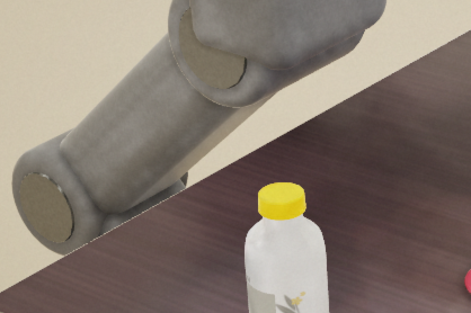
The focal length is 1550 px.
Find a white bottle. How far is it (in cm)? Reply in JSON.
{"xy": [276, 277], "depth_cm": 129.5}
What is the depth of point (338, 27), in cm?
171.0
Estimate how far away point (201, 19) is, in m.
1.694
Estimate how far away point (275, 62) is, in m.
1.667
